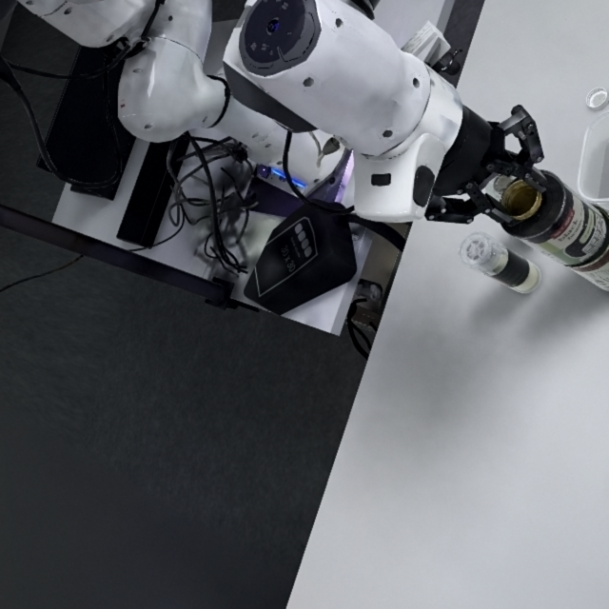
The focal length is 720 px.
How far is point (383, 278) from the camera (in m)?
1.524
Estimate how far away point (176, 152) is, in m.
1.627
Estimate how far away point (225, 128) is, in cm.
113.8
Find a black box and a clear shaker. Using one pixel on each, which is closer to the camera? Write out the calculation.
Black box: at (282, 276), depth ≈ 119.2 cm
Clear shaker: at (483, 260), depth ≈ 87.0 cm
Comparison: 87.0 < 119.2
Closer: clear shaker
